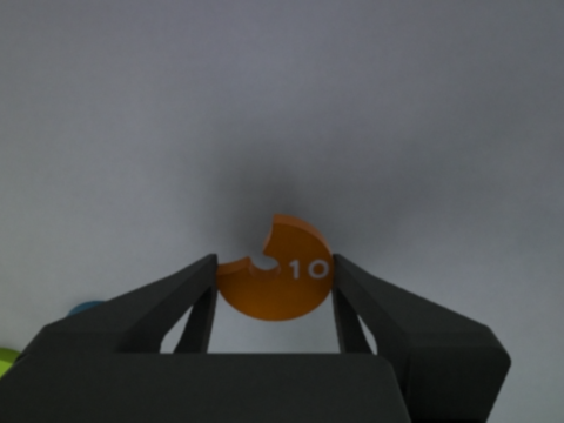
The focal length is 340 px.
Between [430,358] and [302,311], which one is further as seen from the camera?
[302,311]

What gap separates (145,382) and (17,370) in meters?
0.02

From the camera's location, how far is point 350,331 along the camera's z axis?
120 millimetres

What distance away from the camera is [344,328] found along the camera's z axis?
0.396 ft

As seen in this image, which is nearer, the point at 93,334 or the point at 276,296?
the point at 93,334

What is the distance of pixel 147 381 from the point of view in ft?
0.19

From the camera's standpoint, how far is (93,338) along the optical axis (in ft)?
0.21

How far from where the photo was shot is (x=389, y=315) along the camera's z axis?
0.242 feet

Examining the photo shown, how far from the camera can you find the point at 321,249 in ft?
0.43

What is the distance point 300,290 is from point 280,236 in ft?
0.09

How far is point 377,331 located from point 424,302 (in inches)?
0.53

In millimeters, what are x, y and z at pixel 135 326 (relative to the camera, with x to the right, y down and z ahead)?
(-30, 24, 69)

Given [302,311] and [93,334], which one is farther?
[302,311]

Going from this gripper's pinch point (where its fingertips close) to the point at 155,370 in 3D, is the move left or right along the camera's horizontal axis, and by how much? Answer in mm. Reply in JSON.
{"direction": "left", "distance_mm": 19}

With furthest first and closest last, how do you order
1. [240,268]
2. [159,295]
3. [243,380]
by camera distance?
[240,268], [159,295], [243,380]

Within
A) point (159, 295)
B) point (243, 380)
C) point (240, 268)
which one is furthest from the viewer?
point (240, 268)

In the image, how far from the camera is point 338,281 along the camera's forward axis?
0.403 ft

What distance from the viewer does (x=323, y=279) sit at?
0.14 meters

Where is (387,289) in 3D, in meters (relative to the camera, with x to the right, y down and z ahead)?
(0.029, 0.022, 0.091)

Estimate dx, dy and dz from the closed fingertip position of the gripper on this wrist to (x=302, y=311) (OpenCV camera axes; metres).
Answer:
(0.012, 0.020, 0.002)

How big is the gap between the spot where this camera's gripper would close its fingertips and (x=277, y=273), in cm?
0.5

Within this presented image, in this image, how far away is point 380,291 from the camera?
0.293ft

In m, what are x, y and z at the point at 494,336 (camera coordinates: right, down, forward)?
(0.042, 0.025, 0.066)

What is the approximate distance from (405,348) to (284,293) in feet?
0.26

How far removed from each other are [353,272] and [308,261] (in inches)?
1.07

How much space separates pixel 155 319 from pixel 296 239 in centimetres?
6.3
